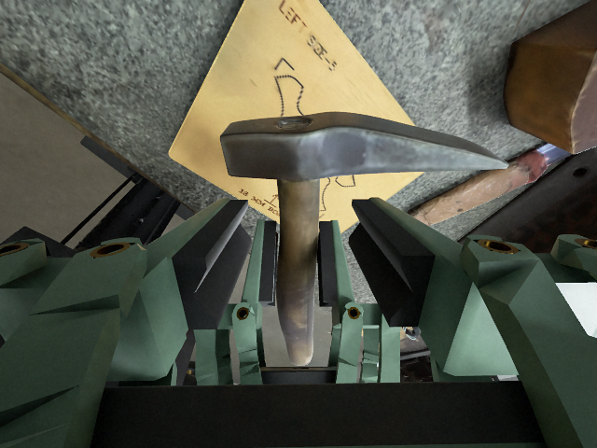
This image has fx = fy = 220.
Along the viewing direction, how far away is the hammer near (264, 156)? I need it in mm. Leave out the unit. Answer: 101
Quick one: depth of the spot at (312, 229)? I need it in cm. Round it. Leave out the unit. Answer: 13
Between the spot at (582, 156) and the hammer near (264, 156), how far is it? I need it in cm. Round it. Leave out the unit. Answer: 33
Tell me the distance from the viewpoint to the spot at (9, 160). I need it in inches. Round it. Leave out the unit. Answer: 47
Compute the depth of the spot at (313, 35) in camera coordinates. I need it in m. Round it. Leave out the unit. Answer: 0.15
